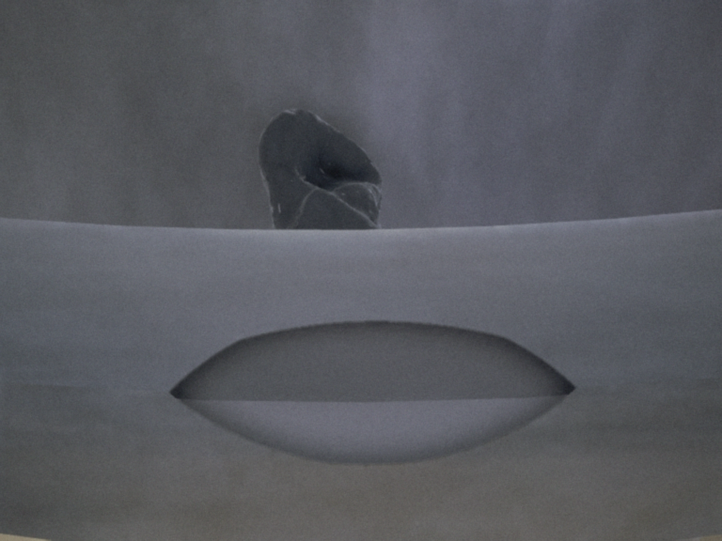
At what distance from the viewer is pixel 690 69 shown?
0.159 metres

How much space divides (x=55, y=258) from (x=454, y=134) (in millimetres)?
228

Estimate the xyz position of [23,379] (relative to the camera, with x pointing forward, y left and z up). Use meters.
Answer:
(0.017, 0.011, -0.003)

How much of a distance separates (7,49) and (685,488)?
0.182m

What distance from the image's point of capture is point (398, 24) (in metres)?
0.213

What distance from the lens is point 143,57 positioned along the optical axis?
0.187 meters

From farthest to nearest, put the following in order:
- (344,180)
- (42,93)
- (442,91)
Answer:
(442,91)
(344,180)
(42,93)

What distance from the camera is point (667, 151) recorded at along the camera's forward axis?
172mm

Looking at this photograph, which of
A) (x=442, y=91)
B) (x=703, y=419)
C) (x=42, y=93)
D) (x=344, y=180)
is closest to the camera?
(x=703, y=419)

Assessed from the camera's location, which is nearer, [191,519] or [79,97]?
[191,519]

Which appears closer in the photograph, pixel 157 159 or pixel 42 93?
pixel 42 93

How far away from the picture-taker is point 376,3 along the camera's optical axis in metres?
0.209

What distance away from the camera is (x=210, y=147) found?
0.725 ft

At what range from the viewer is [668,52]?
0.164 metres

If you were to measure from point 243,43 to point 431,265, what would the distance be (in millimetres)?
212

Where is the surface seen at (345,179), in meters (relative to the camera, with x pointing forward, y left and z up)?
(0.202, 0.006, 0.034)

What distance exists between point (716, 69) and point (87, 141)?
193 mm

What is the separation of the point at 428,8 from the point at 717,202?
0.124 metres

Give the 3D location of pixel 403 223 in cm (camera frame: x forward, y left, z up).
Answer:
(27.0, -2.2, 2.4)

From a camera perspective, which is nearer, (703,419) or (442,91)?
(703,419)

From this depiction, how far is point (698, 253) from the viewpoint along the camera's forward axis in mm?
20

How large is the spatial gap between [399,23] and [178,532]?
22.2cm

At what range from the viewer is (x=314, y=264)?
20 mm
